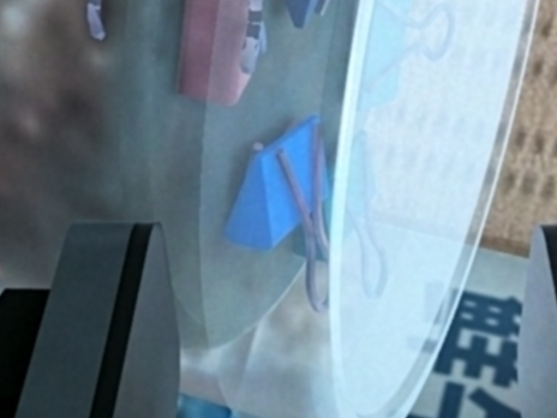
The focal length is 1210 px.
Q1. Estimate depth: the spot at (x=519, y=115). I need it in mm. Tell me briefly.
A1. The camera is 600mm from the spot at (x=519, y=115).

Q2. How much is the distance from the spot at (x=174, y=333) to the spot at (x=31, y=327) in mm? Tell me briefly.
A2. About 17mm, straight-line.

Q3. please estimate depth for the spot at (x=550, y=346)
I need it in mm. Tell me briefly.
A3. It's roughly 92mm from the lens.

Q4. What's the camera depth reading for the spot at (x=31, y=327) in mm? Tell me briefly.
A4. It's about 95mm away.

Q5. Where along the depth axis is the spot at (x=174, y=333), counting from the camera in mm? Tell me briefly.
A5. About 108mm from the camera.

Q6. How long would a straight line from the spot at (x=519, y=115) to the spot at (x=550, y=346) be in mm? Tell me briefly.
A6. Just about 520mm.

